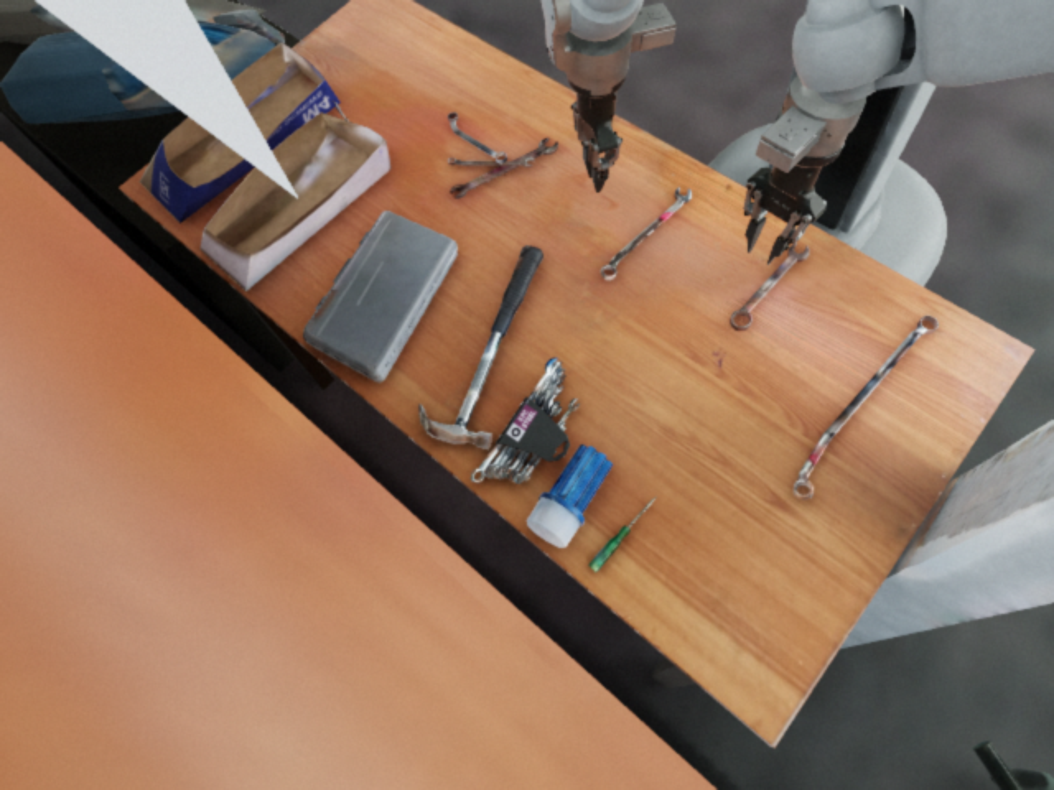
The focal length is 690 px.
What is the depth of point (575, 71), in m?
0.793
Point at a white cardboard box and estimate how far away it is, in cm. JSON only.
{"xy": [323, 176], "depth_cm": 110.6}
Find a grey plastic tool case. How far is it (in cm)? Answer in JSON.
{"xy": [366, 328], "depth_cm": 94.5}
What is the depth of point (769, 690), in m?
0.758
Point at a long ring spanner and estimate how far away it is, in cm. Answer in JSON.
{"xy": [820, 450], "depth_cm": 85.2}
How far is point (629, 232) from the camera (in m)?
1.017
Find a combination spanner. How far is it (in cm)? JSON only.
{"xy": [788, 260], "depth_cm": 96.7}
